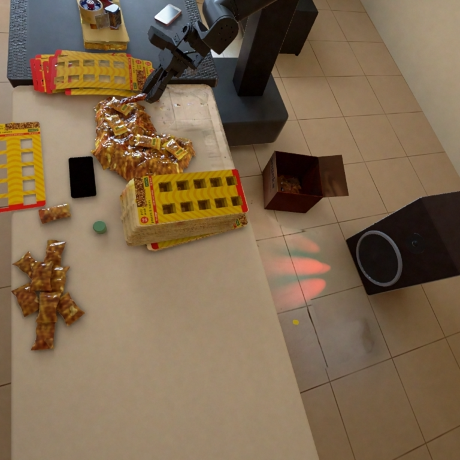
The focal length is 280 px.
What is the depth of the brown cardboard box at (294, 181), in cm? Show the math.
Real size ≈ 54.1 cm
Edges: (263, 180), (347, 185)
Size in pixels = √((347 − 263)² + (185 − 180)²) = 84 px
Depth = focal length × real size / size in pixels = 280 × 54.1 / 84 = 180.3 cm
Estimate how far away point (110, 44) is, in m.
1.124
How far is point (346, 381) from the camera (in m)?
1.609
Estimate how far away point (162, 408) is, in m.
0.747
